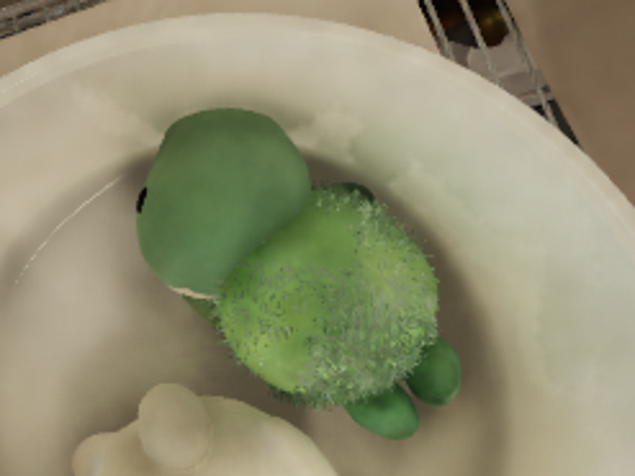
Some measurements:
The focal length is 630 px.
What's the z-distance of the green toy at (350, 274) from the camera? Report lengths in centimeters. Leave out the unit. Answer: 11.4
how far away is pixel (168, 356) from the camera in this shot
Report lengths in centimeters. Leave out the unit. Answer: 13.6
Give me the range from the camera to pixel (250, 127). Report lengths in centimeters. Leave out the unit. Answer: 11.6
